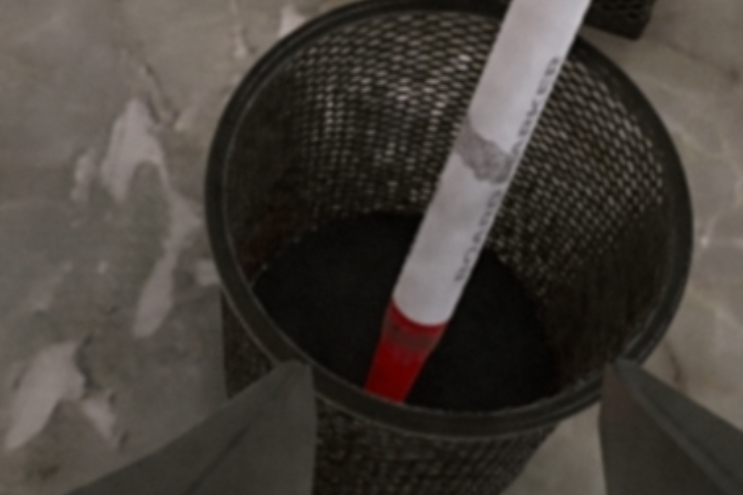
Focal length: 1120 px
Question: teleop check: sideways distance from claw to the black mesh pen cup seen at (478, 423)?
Answer: 4 mm to the right

Question: Please report the distance between the fingertips and the white marker seen at (464, 187).
Answer: about 106 mm

Question: In the left-right direction, how far is the surface at (77, 468) from the fingers?
Answer: 86 mm to the left

